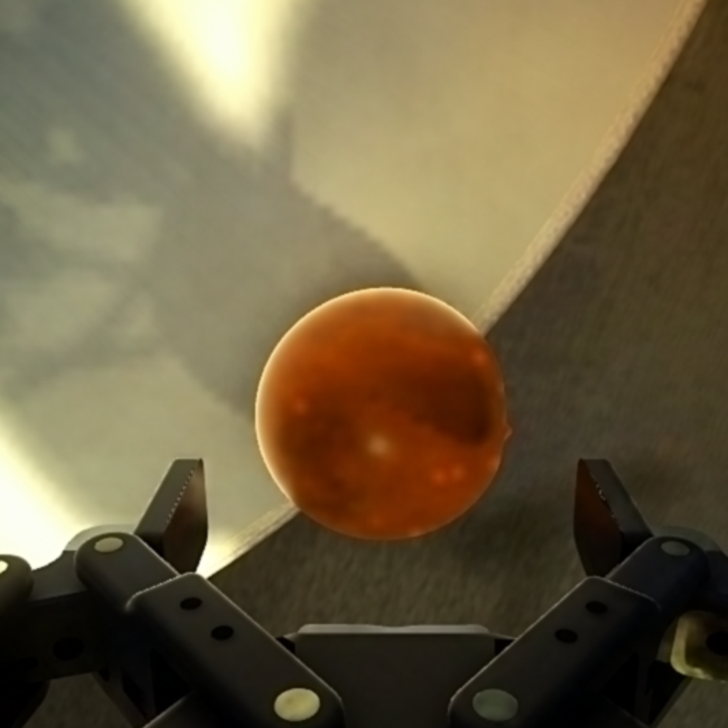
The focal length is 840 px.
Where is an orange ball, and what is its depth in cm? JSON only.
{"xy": [335, 411], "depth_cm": 20.9}
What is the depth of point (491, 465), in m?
0.226
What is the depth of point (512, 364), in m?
1.403
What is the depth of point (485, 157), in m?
0.254
